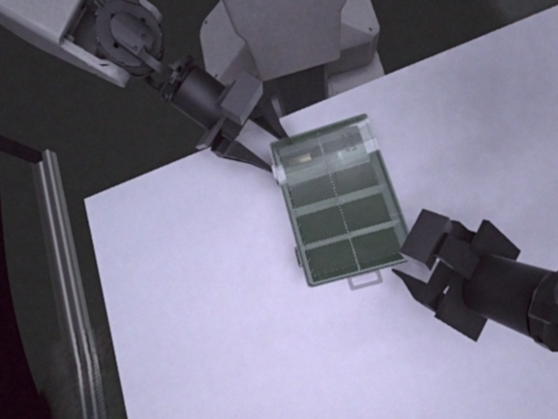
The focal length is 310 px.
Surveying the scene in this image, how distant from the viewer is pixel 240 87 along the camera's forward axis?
1.005 ft

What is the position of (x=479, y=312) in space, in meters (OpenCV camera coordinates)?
(0.179, 0.092, 0.276)

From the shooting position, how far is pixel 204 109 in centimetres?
36.7

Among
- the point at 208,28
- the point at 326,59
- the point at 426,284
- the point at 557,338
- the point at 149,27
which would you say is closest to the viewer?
the point at 557,338

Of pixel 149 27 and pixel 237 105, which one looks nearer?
pixel 237 105

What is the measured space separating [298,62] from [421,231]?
0.459 metres

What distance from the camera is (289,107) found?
0.765 meters

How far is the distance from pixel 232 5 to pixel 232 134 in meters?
0.217

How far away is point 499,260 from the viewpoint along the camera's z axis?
0.271m

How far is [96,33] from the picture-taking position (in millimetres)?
312

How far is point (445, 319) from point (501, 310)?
1.77 inches

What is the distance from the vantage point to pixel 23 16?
0.296 m

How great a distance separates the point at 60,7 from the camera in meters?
0.305

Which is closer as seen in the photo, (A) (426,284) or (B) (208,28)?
(A) (426,284)

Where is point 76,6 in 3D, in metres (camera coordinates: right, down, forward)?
(-0.198, -0.198, 0.310)

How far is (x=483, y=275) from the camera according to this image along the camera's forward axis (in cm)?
26.7

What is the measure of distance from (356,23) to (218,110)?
60.8 centimetres
